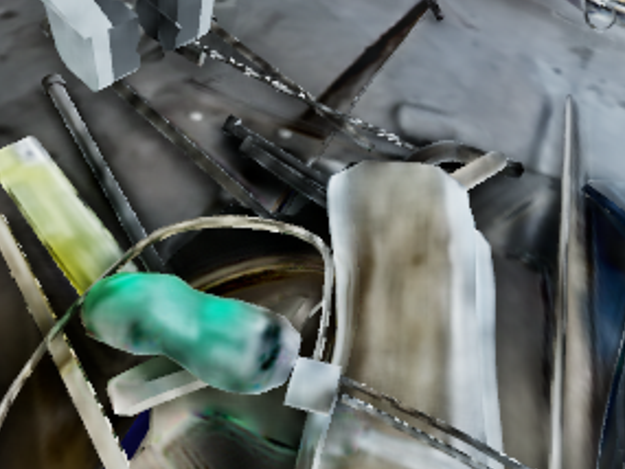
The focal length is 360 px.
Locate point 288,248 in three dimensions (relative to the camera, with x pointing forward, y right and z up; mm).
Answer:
(128, -12, -6)

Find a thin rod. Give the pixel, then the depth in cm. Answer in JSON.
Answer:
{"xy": [183, 141], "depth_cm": 12.9}

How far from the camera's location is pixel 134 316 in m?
0.074

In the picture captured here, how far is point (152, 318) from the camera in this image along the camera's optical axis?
7.5 centimetres

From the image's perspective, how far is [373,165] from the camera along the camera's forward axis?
0.129 meters

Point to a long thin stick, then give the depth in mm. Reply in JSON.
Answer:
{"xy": [558, 459], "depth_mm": 126}

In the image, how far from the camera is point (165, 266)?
0.106 metres

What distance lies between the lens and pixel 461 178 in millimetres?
160

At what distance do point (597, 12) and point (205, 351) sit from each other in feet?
1.063

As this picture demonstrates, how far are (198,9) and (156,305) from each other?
0.083 metres

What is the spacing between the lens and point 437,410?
9.5 centimetres

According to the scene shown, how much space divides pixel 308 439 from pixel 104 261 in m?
0.076

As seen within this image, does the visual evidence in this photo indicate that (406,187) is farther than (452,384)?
Yes

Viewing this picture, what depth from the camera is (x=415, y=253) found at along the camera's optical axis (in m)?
0.117

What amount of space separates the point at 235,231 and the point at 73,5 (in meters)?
0.078

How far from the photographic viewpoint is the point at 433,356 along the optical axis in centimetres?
10.3

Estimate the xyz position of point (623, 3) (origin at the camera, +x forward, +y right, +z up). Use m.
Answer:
(0.273, 0.170, 0.134)
